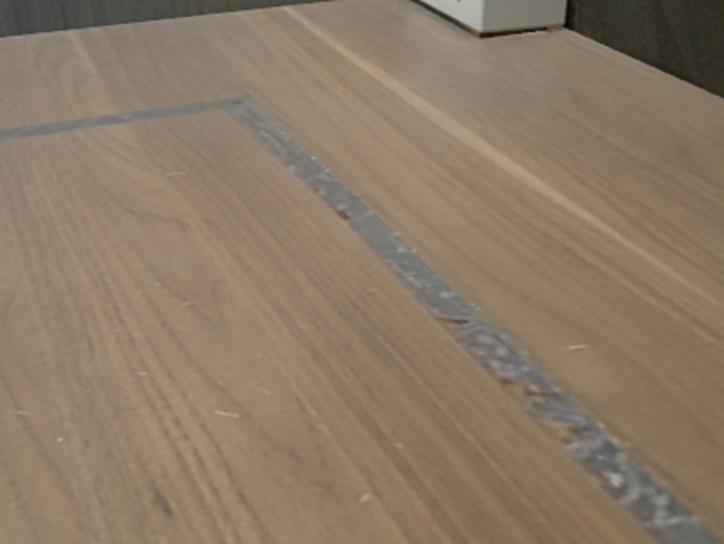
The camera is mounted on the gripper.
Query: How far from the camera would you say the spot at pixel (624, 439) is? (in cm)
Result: Roughly 35.5 centimeters from the viewpoint.
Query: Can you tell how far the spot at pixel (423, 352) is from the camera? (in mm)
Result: Roughly 407 millimeters.
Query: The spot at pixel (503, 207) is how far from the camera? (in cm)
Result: The depth is 52.3 centimeters.
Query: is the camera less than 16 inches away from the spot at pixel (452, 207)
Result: no
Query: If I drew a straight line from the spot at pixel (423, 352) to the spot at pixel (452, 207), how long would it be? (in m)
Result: ~0.134 meters
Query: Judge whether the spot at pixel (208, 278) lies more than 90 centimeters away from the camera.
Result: no
